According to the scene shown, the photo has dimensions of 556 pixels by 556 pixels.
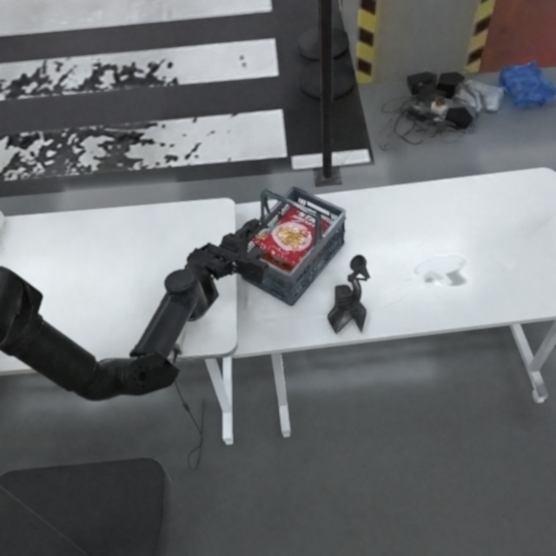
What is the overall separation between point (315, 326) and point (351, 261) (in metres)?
0.217

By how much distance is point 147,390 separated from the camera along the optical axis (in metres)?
1.220

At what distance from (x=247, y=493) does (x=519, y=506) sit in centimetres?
96.5

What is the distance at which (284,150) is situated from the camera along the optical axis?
128.97 inches

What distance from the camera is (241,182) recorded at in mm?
3150

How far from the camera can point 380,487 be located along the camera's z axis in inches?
85.63

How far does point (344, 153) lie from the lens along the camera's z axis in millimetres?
3234

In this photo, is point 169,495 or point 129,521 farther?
point 169,495

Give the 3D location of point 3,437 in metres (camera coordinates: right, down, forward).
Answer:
(-1.090, 0.632, 2.382)

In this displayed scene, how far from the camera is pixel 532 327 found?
8.292 feet

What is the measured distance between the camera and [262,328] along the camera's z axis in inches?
69.71

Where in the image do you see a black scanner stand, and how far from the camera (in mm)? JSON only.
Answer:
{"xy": [343, 294], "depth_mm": 1797}

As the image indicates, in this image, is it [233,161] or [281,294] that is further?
[233,161]

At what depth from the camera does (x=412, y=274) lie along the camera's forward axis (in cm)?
185.0

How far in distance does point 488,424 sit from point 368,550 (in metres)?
0.662

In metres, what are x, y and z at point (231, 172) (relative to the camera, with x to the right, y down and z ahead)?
(-0.248, -0.562, 3.201)

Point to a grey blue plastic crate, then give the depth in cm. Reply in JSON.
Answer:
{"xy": [276, 287], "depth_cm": 178.6}

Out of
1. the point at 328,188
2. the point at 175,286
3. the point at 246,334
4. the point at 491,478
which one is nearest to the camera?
the point at 175,286

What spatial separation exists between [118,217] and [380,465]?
4.251ft
